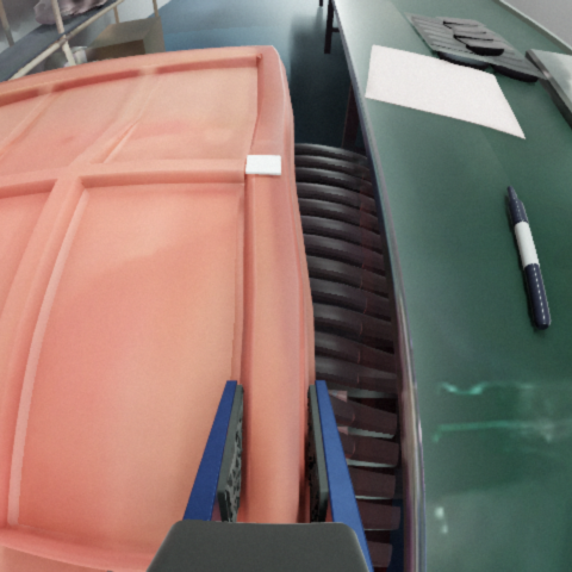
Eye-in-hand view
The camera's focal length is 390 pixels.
> How far off is the white paper sheet at (485, 105) from the hand's fingertips? Measure in inches. Leave out the unit.
17.3
> lateral/vertical alignment correction for the white label at (265, 162)
Measure in inches. Leave out the unit. Count left and up as positive.
[+0.3, +3.4]
